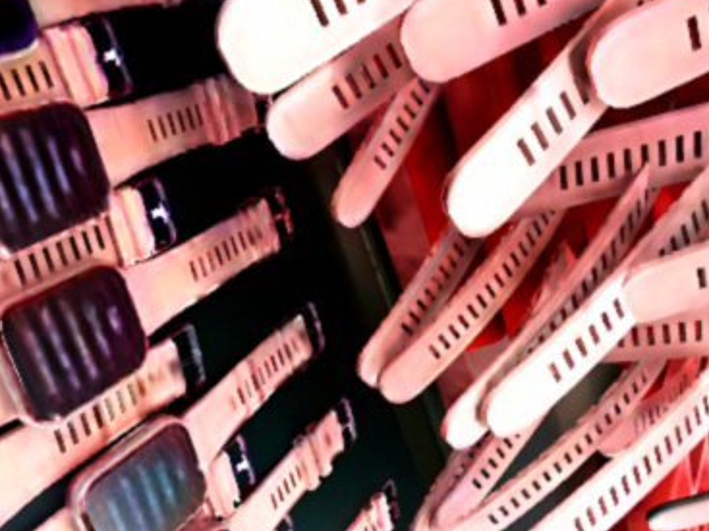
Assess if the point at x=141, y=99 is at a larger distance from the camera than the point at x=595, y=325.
Yes.
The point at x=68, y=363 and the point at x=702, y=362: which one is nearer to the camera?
The point at x=68, y=363.
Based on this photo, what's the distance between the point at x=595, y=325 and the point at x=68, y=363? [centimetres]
14.4 cm.
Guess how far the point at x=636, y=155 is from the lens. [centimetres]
17.6 cm.
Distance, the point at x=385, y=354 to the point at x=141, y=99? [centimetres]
11.5 cm.
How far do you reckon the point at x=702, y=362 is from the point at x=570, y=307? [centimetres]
9.5 cm.
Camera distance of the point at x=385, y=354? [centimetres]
21.9 cm.
